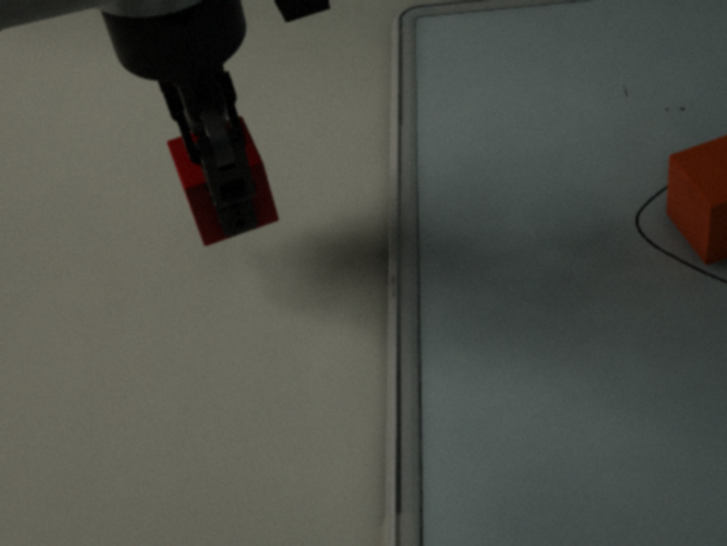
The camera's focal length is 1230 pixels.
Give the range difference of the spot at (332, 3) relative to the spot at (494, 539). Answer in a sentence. Compared with the spot at (494, 539), the spot at (332, 3) is farther from the lens by 36.8 cm.
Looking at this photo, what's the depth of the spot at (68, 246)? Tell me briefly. The depth of the spot at (68, 246) is 84.6 cm.
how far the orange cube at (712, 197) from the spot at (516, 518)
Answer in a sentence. Measured in 3D, the distance from the orange cube at (712, 197) to the spot at (516, 518) is 21.9 cm.
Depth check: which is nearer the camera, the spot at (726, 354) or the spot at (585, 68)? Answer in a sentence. Of the spot at (726, 354) and the spot at (585, 68), the shallower in depth is the spot at (726, 354).
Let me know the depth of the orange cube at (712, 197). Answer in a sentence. The camera sees the orange cube at (712, 197) at a depth of 70.4 cm.
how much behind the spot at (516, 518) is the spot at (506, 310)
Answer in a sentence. With the spot at (516, 518) set to zero depth, the spot at (506, 310) sits at 9.6 cm.
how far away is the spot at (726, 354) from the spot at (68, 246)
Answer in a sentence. The spot at (726, 354) lies at a distance from the spot at (68, 246) of about 44.0 cm.
